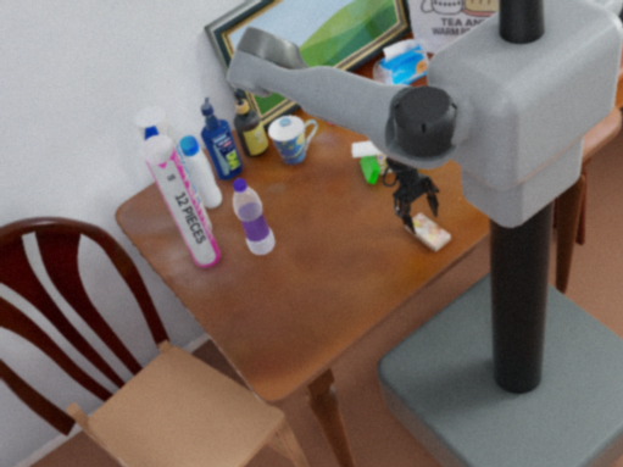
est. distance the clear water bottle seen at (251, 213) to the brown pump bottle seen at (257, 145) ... 1.2 ft
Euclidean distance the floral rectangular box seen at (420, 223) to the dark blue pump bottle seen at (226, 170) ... 1.8 ft
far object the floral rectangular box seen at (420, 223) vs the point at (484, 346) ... the point at (484, 346)
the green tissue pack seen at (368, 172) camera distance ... 6.4 ft
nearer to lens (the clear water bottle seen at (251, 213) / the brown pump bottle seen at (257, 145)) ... the clear water bottle
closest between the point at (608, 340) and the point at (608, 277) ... the point at (608, 340)
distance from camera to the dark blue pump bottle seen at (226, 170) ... 6.7 ft
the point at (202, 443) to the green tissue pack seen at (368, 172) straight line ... 2.6 ft
